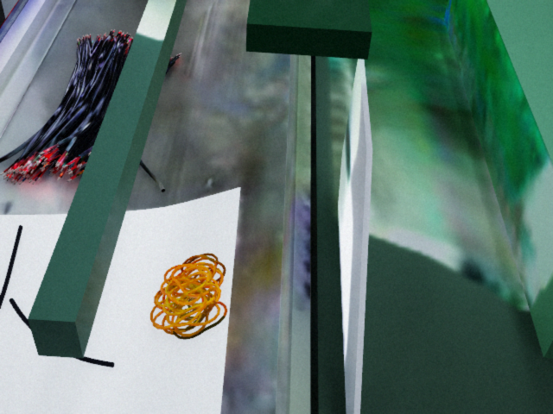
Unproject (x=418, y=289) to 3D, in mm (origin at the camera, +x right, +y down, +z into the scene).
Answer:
(88, 51, 432)

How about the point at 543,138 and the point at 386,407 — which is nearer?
the point at 386,407

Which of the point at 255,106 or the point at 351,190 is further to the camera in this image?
the point at 255,106

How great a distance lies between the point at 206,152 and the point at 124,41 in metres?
0.19

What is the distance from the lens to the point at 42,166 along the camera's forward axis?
1.932 ft

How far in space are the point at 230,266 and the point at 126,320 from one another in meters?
0.08

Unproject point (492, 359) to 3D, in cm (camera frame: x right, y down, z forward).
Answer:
(12.3, 8.6, 39.6)

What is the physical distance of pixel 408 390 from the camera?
37.8cm

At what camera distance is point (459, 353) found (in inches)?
15.68

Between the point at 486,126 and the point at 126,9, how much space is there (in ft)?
1.52

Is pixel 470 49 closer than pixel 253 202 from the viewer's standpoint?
No

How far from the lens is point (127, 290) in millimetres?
491

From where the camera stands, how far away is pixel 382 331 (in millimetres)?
407

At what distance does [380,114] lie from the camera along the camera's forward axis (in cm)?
57.0

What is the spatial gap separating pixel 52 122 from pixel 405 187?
325 mm

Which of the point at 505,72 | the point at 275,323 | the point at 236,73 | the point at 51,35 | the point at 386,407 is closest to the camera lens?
the point at 386,407

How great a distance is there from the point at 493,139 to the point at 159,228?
10.19 inches

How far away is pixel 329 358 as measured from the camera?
1.282ft

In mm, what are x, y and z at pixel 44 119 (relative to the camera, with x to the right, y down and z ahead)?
(-213, -81, 644)

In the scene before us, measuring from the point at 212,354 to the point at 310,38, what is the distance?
203 millimetres

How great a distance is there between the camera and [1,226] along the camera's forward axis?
0.54 metres

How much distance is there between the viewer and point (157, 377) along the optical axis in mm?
430

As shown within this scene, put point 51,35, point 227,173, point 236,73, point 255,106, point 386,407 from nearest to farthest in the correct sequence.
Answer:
point 386,407
point 227,173
point 255,106
point 236,73
point 51,35
